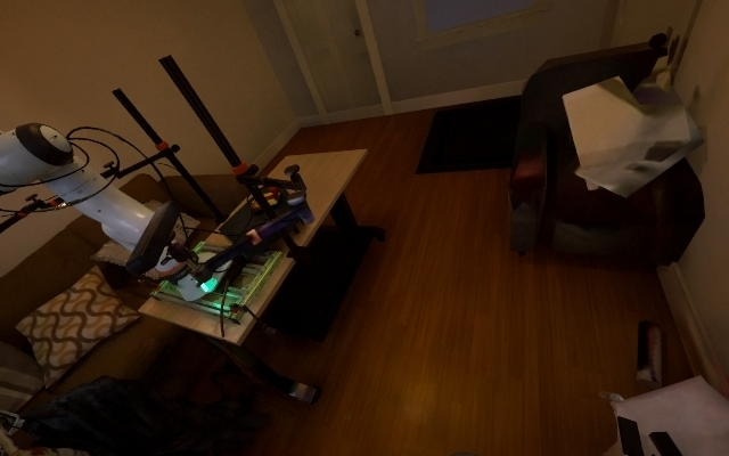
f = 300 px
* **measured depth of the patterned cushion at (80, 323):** 1.56 m.
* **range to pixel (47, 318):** 1.57 m.
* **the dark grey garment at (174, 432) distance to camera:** 1.15 m.
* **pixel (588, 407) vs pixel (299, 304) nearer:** Pixel (588, 407).
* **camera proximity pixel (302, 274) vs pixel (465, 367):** Pixel (465, 367).
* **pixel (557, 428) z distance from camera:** 1.15 m.
